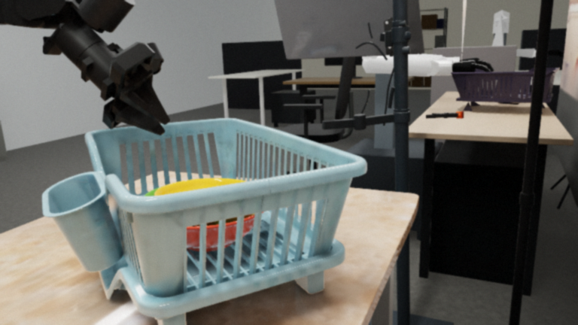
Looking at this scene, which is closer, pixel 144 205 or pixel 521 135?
pixel 144 205

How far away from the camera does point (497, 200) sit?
6.363 feet

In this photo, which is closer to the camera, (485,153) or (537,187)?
(537,187)

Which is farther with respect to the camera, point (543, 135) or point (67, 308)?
point (543, 135)

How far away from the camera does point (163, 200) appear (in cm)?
39.9

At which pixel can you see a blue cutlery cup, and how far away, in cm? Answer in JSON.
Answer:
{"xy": [77, 226], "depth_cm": 52.5}

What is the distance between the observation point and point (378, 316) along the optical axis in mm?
986

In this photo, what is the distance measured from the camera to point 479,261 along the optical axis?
203.3cm

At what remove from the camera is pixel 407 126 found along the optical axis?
145.8 cm

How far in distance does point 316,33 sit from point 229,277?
3.486ft

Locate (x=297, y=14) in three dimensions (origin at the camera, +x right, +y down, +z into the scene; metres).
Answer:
(0.027, -0.461, 1.394)

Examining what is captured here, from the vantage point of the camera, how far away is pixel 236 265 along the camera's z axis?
19.90 inches

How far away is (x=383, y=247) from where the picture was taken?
0.728 meters

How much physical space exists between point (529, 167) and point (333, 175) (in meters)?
0.733

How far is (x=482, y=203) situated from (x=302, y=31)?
1.146 meters

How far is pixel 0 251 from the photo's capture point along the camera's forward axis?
2.499ft

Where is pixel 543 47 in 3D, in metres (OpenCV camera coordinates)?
(0.539, -0.244, 0.950)

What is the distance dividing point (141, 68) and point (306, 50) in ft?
2.804

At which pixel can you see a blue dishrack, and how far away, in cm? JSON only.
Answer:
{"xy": [163, 283], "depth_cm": 46.9}
